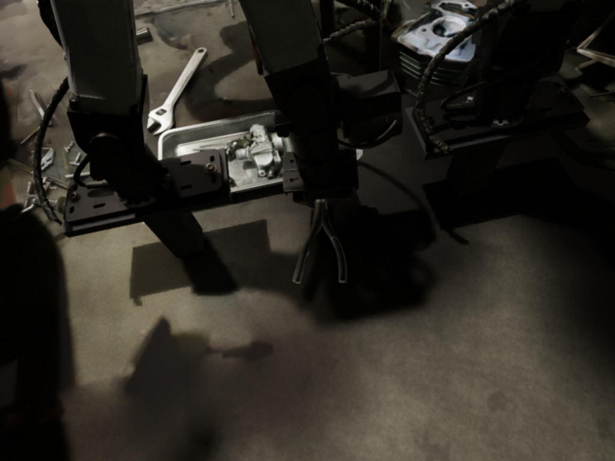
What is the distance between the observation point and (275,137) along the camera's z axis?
0.660 m

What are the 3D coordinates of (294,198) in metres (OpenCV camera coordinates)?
(-0.018, -0.045, 0.530)

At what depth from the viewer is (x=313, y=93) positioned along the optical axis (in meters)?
0.349

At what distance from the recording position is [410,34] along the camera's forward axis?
25.72 inches

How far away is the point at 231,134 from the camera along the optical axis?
74.1cm

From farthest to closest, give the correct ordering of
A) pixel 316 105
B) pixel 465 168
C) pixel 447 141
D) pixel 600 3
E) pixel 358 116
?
pixel 600 3
pixel 465 168
pixel 447 141
pixel 358 116
pixel 316 105

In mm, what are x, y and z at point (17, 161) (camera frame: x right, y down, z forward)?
(-578, -137, 758)

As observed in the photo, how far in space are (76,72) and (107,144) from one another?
0.069 metres

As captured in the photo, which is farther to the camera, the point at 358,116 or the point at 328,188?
the point at 328,188

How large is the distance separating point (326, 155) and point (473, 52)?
1.187 feet

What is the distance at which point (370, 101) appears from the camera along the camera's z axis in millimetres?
395

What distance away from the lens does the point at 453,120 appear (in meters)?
0.481

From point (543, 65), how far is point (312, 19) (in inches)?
10.74

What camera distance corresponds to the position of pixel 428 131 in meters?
0.437

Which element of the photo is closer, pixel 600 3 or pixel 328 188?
pixel 328 188

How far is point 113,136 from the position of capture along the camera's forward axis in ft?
1.182

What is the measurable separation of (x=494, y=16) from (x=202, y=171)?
35.8 centimetres
